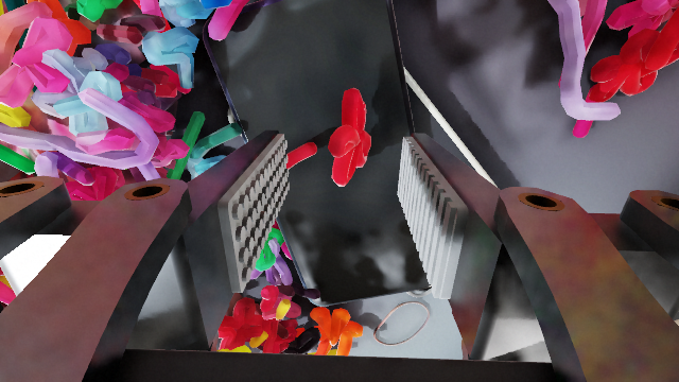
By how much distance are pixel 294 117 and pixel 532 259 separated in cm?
12.4

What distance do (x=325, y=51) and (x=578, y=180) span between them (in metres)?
0.16

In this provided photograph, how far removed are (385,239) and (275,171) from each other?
96 mm

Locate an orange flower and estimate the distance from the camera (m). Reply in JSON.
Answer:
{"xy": [340, 326], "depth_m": 0.210}

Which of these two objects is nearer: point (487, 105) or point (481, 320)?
point (481, 320)

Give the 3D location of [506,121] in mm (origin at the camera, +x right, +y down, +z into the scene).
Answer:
(88, -37, 159)

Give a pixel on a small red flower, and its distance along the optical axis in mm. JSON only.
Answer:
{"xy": [347, 140], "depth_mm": 110}

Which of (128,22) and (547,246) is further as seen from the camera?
(128,22)

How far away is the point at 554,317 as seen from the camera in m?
0.03

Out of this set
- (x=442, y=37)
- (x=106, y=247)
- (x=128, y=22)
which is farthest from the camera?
(x=442, y=37)

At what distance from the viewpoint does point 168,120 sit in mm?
130

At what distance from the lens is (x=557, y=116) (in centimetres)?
15.8

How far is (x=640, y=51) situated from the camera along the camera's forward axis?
0.407 feet

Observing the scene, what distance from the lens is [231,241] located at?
58mm

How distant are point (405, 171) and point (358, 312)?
15.3cm

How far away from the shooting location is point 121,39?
0.372 ft

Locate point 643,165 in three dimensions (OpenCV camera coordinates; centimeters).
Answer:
(16.8, -1.4, 16.7)

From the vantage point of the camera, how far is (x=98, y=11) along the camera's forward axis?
11.3 centimetres

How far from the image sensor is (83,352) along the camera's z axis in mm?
21
